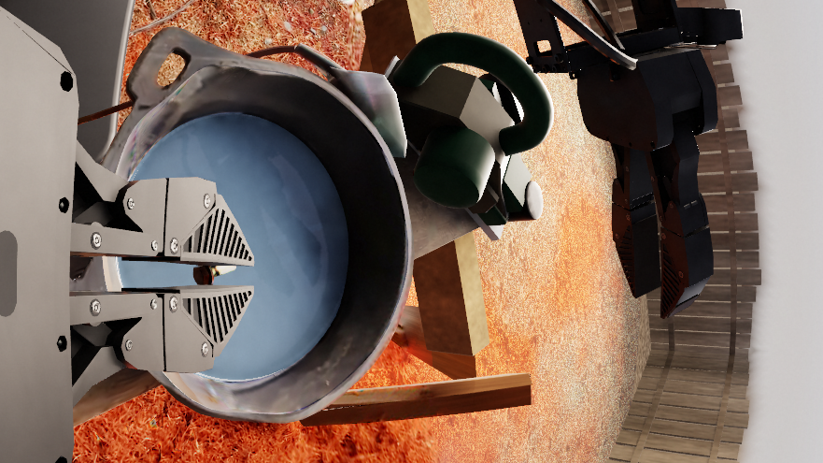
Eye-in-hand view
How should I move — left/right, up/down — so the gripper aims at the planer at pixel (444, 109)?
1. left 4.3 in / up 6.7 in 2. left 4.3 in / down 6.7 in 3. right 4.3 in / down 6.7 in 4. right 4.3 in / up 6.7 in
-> 4. right 4.3 in / up 6.7 in
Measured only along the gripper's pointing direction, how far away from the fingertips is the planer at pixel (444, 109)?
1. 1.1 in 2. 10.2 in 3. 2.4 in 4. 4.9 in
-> 2. 10.2 in
